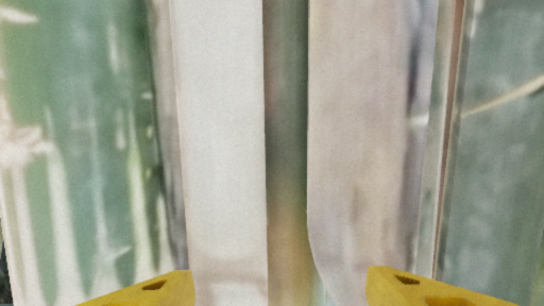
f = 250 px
Exercise: find the lateral displacement from the fingertips to the spot at (x=517, y=149). No need to be exact. Tell me briefly. -> Around 11 cm to the right.
How far should you strafe to line up with the spot at (x=45, y=111)? No need to be exact. Tell me briefly. -> Around 10 cm to the left.
How much approach distance remains between the fingertips and the spot at (x=301, y=190)? No need to be exact. Tell me briefly. -> 5 cm or so.
Estimate how much forward motion is left before the fingertips draw even with the spot at (x=517, y=149). No need to be exact. Tell me briefly. -> 4 cm along the approach axis.
Does aligning the hand with the spot at (x=301, y=190) involve moving right? -> Yes.
